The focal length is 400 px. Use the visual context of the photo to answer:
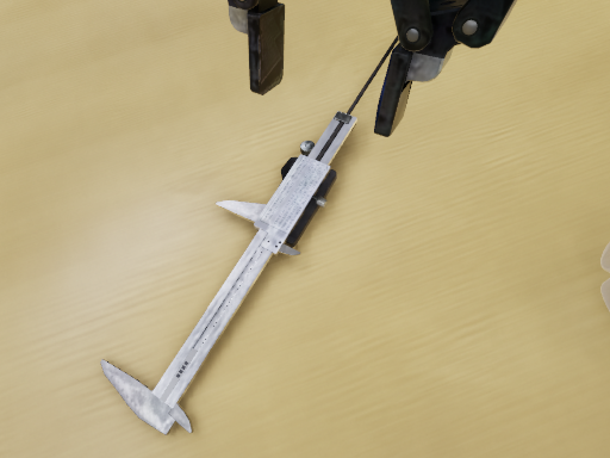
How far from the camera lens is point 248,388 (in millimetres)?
226

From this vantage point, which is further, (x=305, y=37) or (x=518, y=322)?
(x=305, y=37)

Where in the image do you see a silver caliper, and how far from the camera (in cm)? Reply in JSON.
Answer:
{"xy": [294, 197], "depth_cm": 26.9}

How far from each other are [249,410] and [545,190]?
23.6 cm

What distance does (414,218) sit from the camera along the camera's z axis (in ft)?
0.90

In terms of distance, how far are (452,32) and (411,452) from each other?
19.4 centimetres

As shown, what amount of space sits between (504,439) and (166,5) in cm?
46.0

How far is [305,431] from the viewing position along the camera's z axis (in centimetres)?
21.5

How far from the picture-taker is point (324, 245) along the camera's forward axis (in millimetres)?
267

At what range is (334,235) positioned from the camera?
0.885 feet

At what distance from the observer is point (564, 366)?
0.738 feet

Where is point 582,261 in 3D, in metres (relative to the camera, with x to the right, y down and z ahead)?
(0.167, 0.020, 0.253)

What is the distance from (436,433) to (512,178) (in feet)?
0.57

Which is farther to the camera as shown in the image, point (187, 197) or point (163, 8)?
point (163, 8)

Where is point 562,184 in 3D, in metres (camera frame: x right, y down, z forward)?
(0.172, -0.030, 0.280)

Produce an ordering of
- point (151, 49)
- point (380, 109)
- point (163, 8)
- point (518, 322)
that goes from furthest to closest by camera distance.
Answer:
point (163, 8), point (151, 49), point (518, 322), point (380, 109)

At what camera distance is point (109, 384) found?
9.06 inches

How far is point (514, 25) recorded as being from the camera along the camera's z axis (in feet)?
1.18
